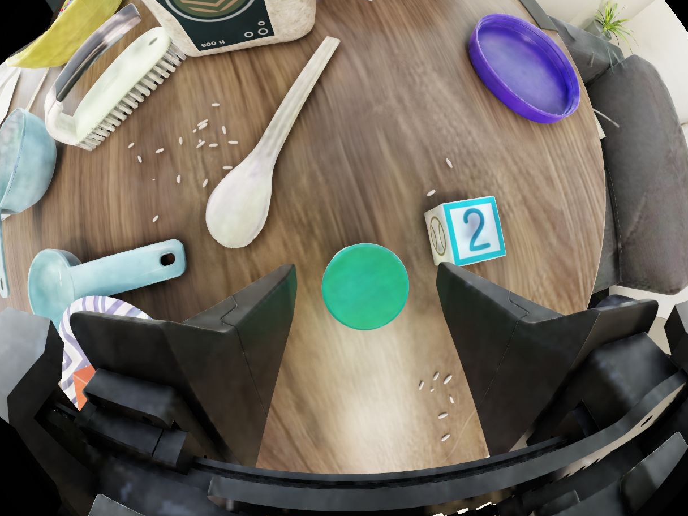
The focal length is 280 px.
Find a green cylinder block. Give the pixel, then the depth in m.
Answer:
(357,271), 0.092 m

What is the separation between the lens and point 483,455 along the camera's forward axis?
0.155m

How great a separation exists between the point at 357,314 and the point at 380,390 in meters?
0.087

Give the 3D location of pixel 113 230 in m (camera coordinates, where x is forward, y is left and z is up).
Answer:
(0.152, 0.160, 0.019)

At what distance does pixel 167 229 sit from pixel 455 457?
0.245 metres

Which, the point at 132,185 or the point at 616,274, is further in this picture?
the point at 616,274

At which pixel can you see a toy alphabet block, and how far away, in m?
(478, 223), 0.122 m

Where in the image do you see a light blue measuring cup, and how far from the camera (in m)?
(33, 182), 0.120 m

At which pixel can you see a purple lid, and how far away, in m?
[504, 69], 0.149 m

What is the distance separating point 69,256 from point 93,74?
0.580ft

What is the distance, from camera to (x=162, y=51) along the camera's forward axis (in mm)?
125

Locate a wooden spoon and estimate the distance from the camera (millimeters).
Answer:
[232,216], 150 millimeters

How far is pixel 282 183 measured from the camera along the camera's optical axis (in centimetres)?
15.2

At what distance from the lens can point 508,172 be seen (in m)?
0.152

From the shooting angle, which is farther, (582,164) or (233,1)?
(582,164)

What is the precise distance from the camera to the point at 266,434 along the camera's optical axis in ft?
0.504

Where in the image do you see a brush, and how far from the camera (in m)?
(107, 89), 0.125 m

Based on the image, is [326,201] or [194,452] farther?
[326,201]

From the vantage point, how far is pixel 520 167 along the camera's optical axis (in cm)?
15.2

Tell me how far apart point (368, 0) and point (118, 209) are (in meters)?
0.236

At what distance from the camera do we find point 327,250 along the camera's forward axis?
152 millimetres

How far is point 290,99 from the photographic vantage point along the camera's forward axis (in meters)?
0.147

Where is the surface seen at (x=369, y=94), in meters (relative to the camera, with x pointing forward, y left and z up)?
(0.151, -0.015, 0.099)
